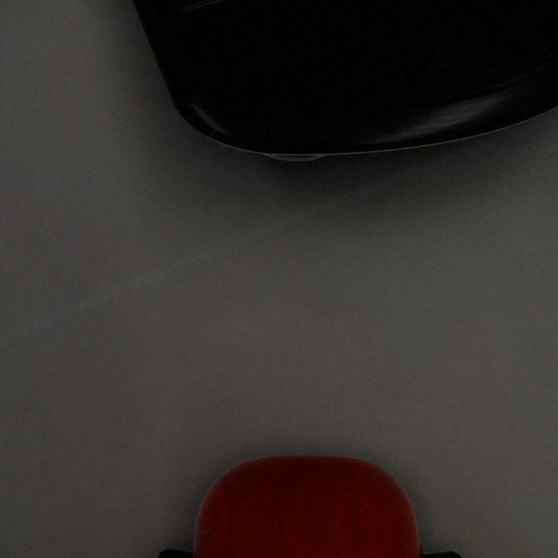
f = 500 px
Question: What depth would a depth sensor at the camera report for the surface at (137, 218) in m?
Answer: 0.14 m.

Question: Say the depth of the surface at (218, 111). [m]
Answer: 0.11 m.

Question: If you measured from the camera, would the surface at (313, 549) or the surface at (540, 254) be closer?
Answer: The surface at (313, 549).

